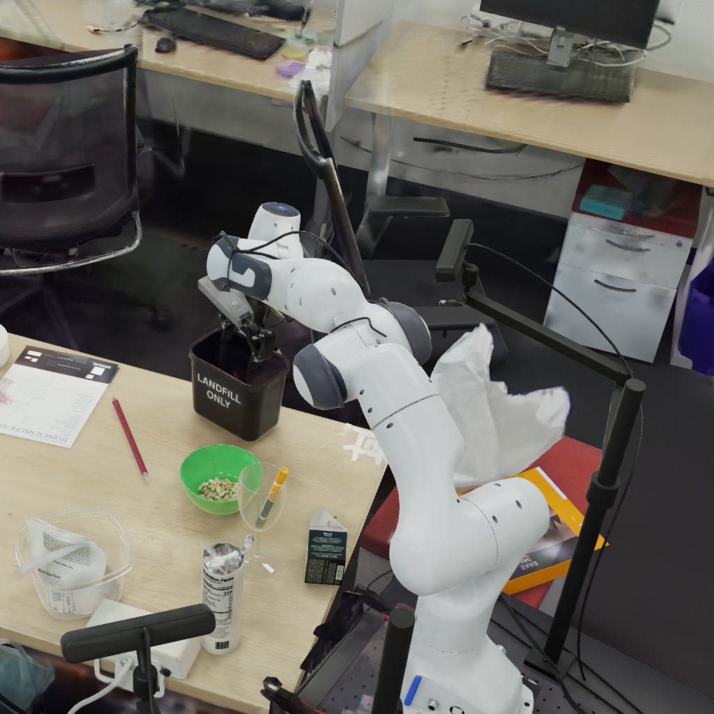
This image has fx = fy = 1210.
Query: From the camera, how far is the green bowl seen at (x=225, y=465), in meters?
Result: 2.34 m
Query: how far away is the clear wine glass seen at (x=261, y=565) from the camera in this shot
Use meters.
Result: 2.17 m
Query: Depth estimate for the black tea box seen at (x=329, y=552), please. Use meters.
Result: 2.14 m
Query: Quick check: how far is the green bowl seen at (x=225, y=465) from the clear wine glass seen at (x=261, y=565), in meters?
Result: 0.25 m
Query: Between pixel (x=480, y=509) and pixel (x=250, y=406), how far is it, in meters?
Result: 0.81 m
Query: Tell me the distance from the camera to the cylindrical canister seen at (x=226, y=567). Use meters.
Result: 1.92 m
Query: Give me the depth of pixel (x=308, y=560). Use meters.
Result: 2.13 m
